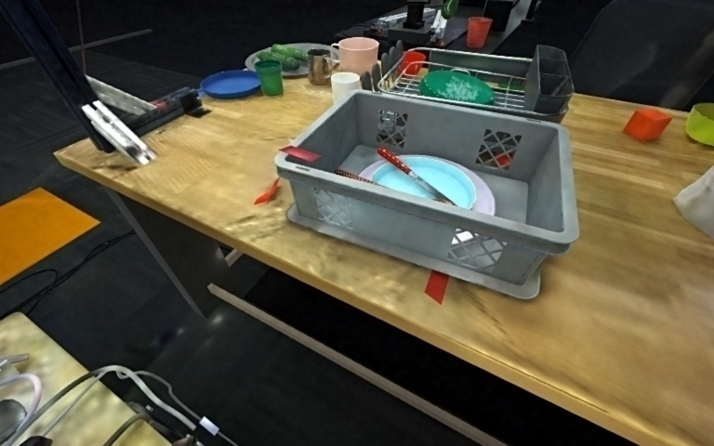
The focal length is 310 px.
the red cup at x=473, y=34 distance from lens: 1077 millimeters.
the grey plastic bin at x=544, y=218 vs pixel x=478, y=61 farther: Pixel x=478, y=61.
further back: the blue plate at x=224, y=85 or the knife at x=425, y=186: The blue plate.
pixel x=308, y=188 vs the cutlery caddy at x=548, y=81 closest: Pixel x=308, y=188.
